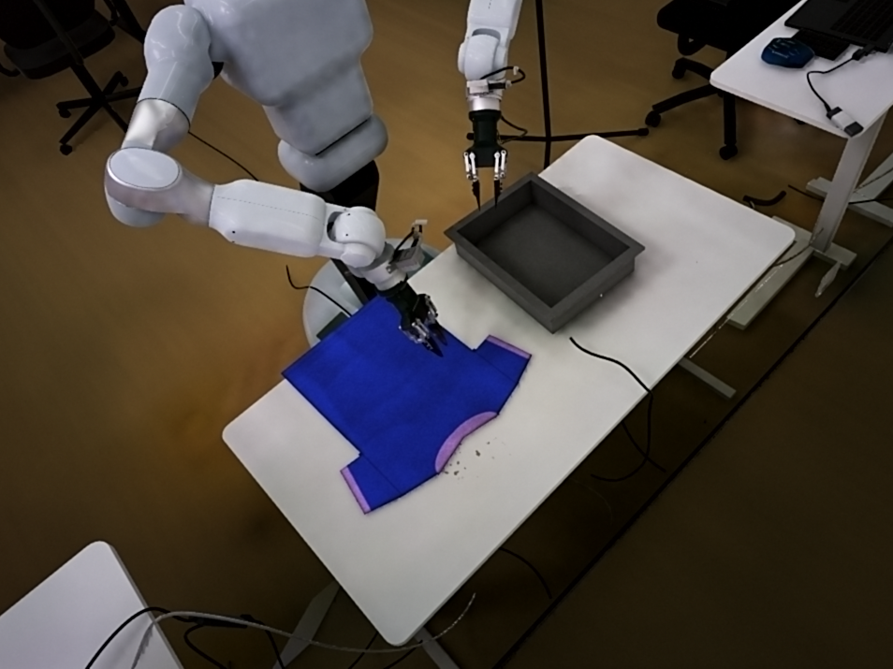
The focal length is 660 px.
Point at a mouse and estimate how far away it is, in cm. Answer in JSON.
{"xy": [775, 50], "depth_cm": 146.1}
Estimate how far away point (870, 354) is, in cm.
206.9
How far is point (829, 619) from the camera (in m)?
1.661
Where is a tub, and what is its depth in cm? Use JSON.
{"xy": [534, 222], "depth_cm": 160.1}
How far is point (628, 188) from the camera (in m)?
1.624
